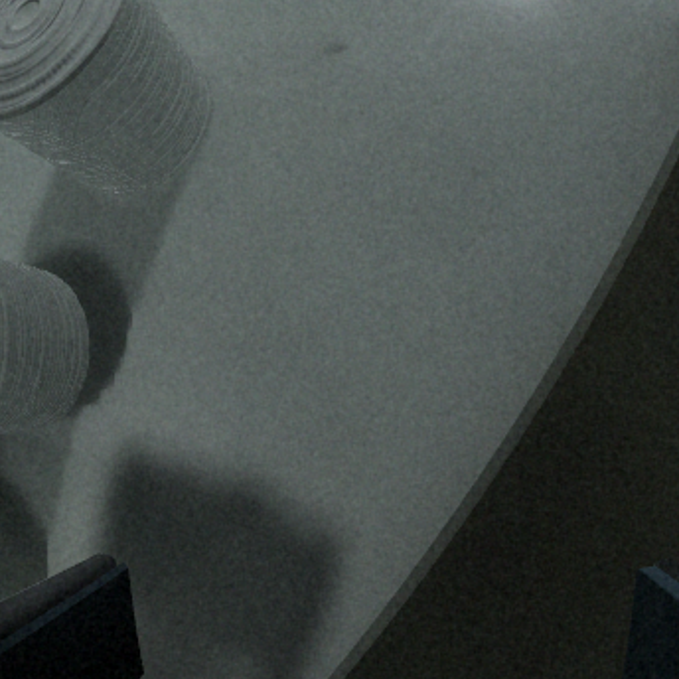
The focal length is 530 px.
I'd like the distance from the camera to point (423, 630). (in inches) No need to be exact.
Maybe 6 inches.
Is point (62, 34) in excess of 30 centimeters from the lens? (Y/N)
N.
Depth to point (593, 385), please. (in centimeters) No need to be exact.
About 14 centimeters from the camera.
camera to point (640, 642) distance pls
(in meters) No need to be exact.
0.06 meters from the camera.
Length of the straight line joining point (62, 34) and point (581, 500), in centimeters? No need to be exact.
Around 25 centimeters, point to point.
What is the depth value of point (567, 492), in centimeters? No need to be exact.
14 centimeters or so.
